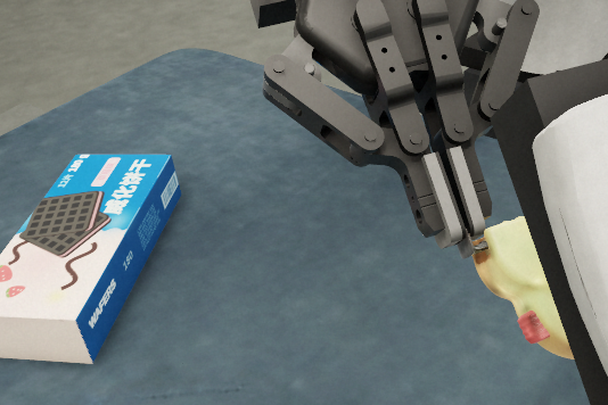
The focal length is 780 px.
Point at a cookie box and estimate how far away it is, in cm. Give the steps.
Location: (62, 248)
Opposite edges: (21, 227), (133, 286)
Span in the image = √((133 − 21)² + (286 − 227)²) = 127 px
Real span ≈ 10.6 cm
Depth = focal length × real span ÷ span in the image = 780 × 10.6 ÷ 127 = 65.1 cm
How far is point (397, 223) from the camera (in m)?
0.653
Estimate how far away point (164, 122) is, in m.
0.842
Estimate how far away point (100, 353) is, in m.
0.574
